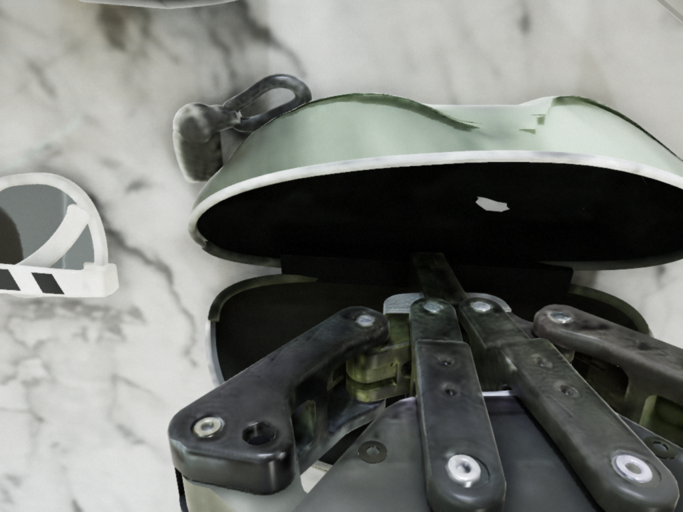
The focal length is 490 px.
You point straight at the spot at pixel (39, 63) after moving one hundred twenty-seven millimetres left and seventy millimetres up.
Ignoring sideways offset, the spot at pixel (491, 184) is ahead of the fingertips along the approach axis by twelve millimetres.
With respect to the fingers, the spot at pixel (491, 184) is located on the right.
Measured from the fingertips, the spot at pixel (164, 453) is one hundred thirty-six millimetres away.
